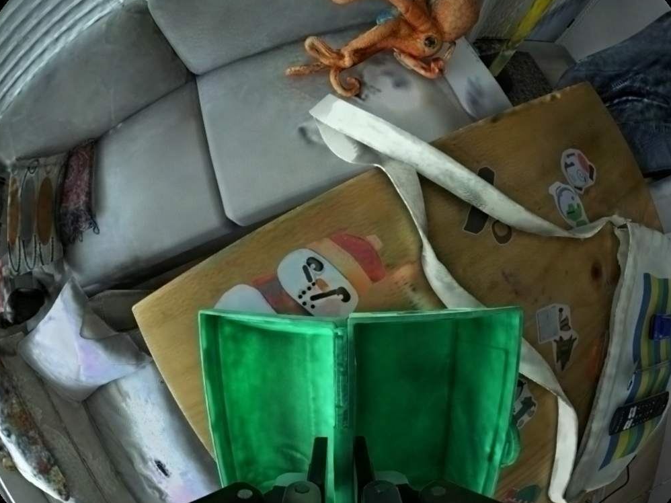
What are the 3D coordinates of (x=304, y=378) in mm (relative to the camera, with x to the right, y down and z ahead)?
(-17, 69, 144)

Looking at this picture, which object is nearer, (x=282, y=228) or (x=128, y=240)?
(x=282, y=228)

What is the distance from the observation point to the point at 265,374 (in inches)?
5.95

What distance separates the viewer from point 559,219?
20.8 centimetres

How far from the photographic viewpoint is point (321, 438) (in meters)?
0.111

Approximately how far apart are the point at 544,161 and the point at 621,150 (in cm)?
17.5

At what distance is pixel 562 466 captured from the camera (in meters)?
0.166

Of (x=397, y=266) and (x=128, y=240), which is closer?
(x=397, y=266)

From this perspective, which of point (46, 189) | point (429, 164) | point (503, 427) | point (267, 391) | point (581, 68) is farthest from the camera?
point (46, 189)

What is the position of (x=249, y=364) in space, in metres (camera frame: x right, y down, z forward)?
(-0.049, 0.064, 0.150)

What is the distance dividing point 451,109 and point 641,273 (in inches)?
29.87

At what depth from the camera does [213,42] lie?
676 mm

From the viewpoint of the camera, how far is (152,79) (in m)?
0.694

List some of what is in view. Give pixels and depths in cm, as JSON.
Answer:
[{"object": "white pillow", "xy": [59, 333], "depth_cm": 59.0}, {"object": "tote bag", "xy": [390, 143], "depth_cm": 20.0}, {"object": "red cushion", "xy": [72, 189], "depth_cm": 70.5}, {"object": "patterned cushion", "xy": [37, 206], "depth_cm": 64.9}, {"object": "black remote control", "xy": [616, 415], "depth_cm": 16.6}, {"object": "blue toy car", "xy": [652, 324], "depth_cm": 18.0}]

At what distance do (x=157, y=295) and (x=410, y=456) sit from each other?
22.3 centimetres

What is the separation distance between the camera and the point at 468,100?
0.786 m

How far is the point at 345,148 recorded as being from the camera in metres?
0.235

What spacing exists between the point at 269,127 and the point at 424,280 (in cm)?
73.6
